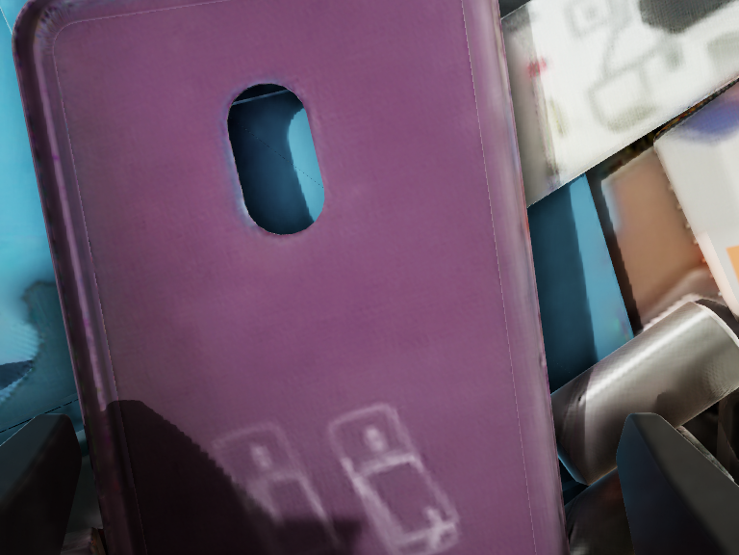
Question: Along the viewing direction, how far away is the point at <262, 105>? Use centimeters. Reply in plain English.
Answer: Maybe 12.4 cm.

Question: What's the depth to the point at <413, 419>? Use centimeters. Reply in plain English.
Answer: Somewhere near 11.6 cm.

Question: Depth reading at the point at <716, 431>? Use centimeters. Reply in plain English.
Answer: The depth is 15.1 cm.

Question: Find the depth of the point at <461, 34>. Use centimeters. Reply in plain English.
Answer: Roughly 11.1 cm from the viewpoint.

Question: Please report the distance between the lens and the point at <36, 92>. Use centimeters. Reply in plain English.
Answer: Roughly 11.0 cm from the viewpoint.

